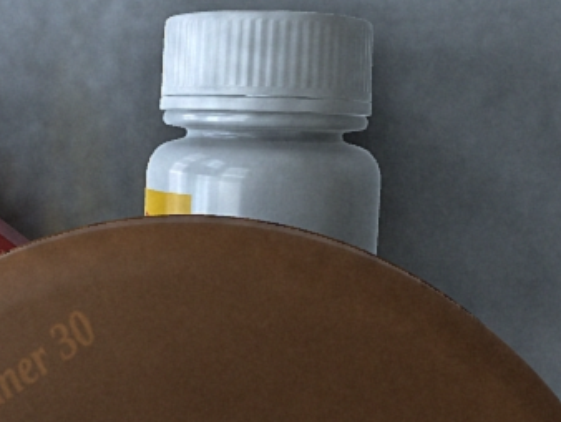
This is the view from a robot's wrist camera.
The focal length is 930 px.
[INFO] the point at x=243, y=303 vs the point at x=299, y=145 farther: the point at x=299, y=145
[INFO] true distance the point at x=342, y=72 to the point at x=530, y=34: 4.8 cm
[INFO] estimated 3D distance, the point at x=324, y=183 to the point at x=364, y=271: 4.9 cm
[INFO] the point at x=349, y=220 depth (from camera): 13.4 cm
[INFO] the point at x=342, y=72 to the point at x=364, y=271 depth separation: 5.2 cm
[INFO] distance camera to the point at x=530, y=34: 16.6 cm
